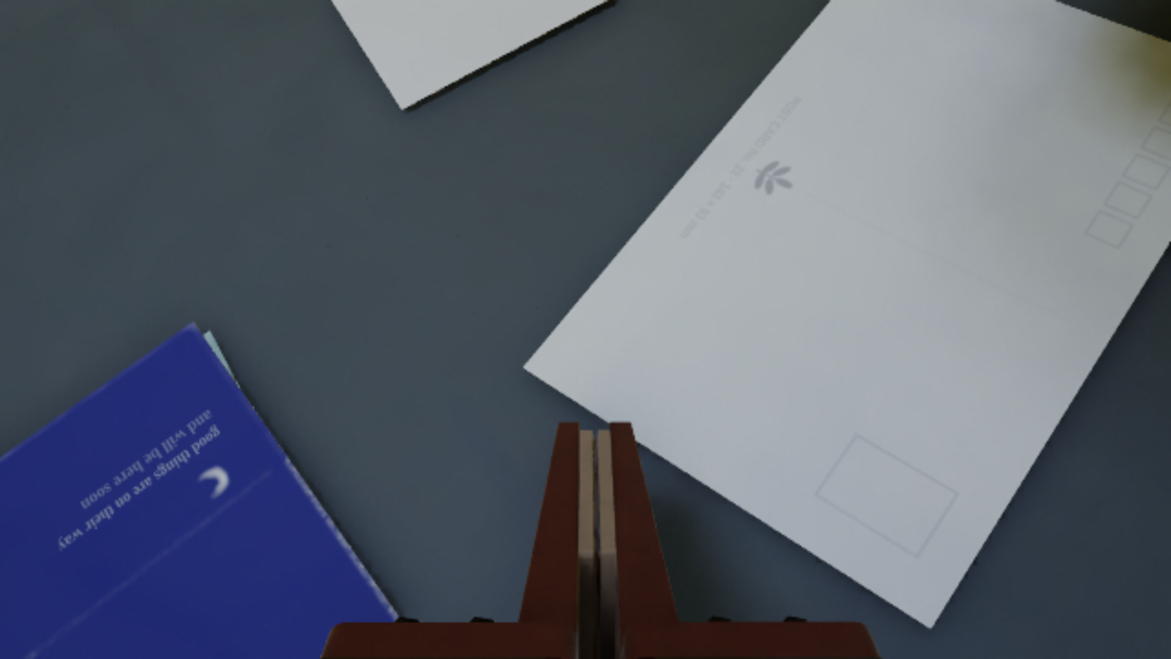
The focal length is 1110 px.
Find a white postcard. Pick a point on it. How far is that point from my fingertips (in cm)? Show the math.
Where the fingertips would meet: pixel (594, 489), depth ≈ 18.3 cm
White postcard: pixel (859, 255), depth ≈ 22.7 cm
Ahead = object depth − fingertip depth = 22.7 − 18.3 = 4.4 cm
Right of the fingertips ≈ 5.5 cm
Down from the fingertips ≈ -4.2 cm
Total distance = √(ahead² + right² + down²) = √(4.4² + 5.5² + (-4.2)²) = 8.2 cm
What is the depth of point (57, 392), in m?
0.244
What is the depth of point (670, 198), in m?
0.242
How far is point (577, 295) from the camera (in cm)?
23.5
